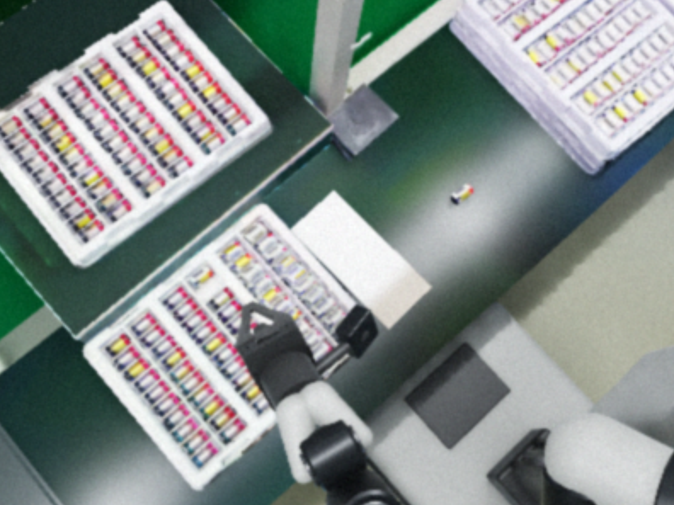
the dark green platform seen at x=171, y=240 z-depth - 101 cm
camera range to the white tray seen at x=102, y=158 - 101 cm
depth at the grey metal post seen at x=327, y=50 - 99 cm
